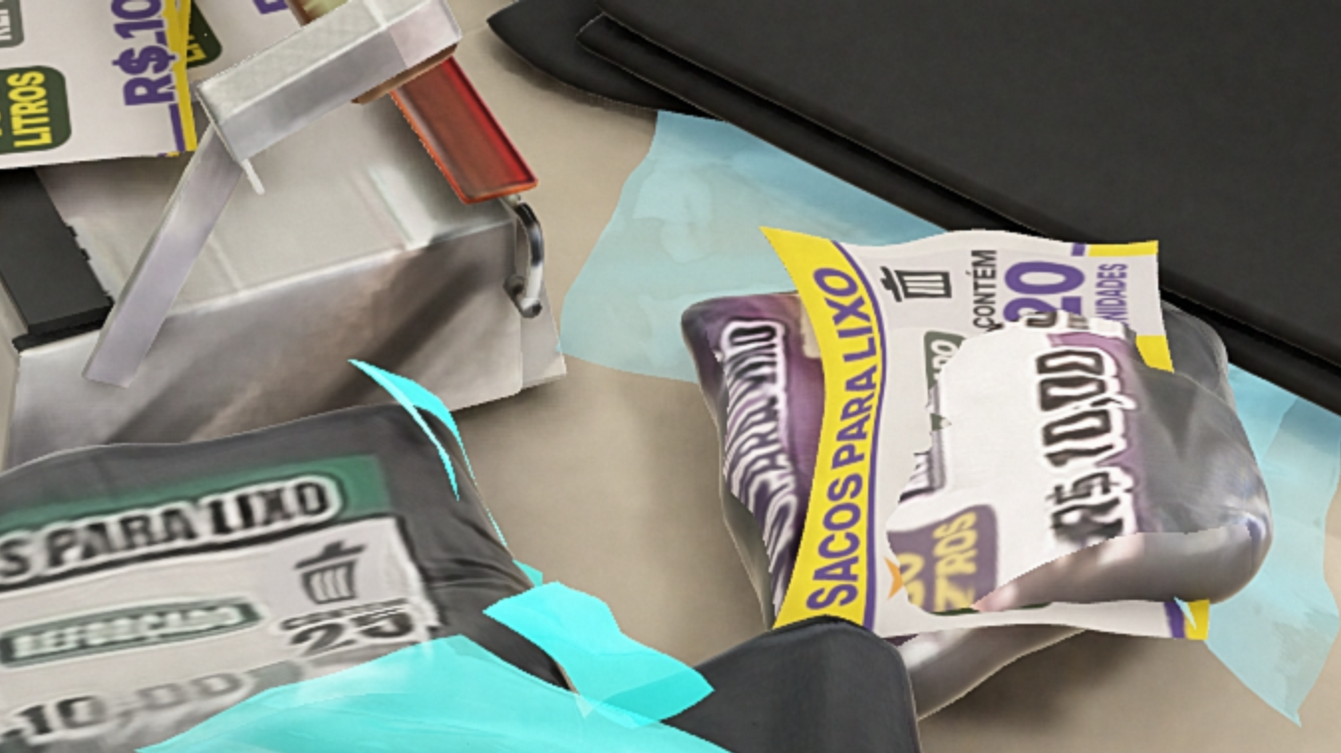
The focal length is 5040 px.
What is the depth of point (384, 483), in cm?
114.2
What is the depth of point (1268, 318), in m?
1.223
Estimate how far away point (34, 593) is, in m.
1.118
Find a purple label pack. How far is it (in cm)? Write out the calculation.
Position in the image: (1042, 426)
Opposite edges: (950, 426), (1325, 542)
Apparent size = sqrt((1325 - 950)^2 + (542 - 426)^2) = 393 px
Physical size: about 9.3 cm
Distance from the camera = focal length * physical size / apparent size = 5040 * 9.3 / 393 = 119.3 cm
